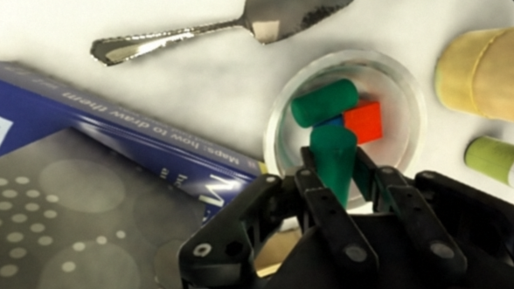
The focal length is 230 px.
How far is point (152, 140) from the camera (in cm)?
18.2
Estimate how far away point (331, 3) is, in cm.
22.6
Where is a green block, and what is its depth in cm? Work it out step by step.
Position in the image: (332, 98)
Edge pixels: (292, 116), (356, 89)
Apparent size = √((356 − 292)² + (116 − 89)²) = 69 px
Actual size ≈ 6.6 cm
Depth = focal length × actual size / apparent size = 230 × 6.6 / 69 = 22.0 cm
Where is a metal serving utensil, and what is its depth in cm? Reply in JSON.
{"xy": [282, 16], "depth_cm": 21.9}
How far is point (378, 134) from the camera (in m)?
0.244
